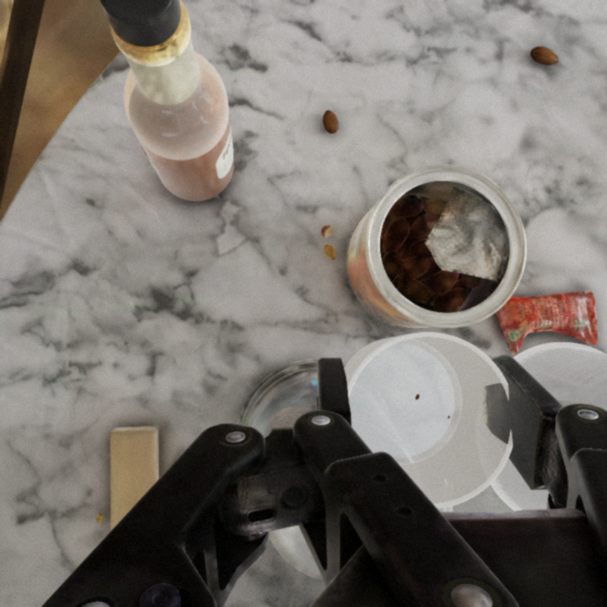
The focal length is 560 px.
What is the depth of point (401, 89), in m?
0.359
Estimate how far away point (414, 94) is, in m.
0.360
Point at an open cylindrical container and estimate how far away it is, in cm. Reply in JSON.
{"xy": [414, 264], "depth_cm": 33.2}
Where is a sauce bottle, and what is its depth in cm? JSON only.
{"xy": [187, 148], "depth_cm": 24.9}
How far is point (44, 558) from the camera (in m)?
0.324
